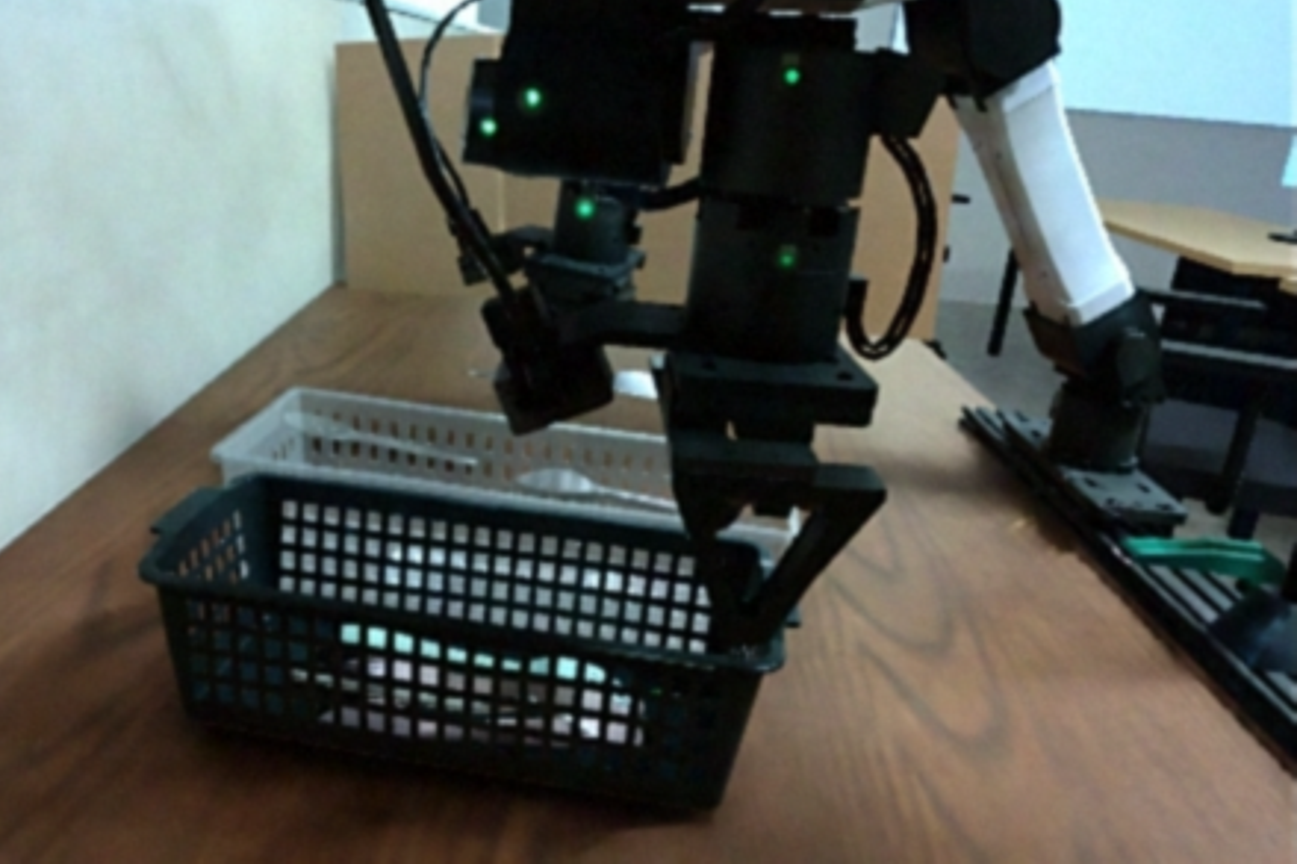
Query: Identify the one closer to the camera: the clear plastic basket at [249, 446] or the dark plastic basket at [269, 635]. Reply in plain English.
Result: Checking the clear plastic basket at [249, 446] against the dark plastic basket at [269, 635], the one with less depth is the dark plastic basket.
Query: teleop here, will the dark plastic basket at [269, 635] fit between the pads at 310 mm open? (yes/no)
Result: Yes
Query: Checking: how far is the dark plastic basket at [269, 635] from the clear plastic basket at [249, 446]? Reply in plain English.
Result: The straight-line distance between the dark plastic basket at [269, 635] and the clear plastic basket at [249, 446] is 189 mm.
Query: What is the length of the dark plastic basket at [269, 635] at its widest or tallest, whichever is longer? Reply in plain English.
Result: Based on the photo, the length of the dark plastic basket at [269, 635] is estimated at 273 mm.
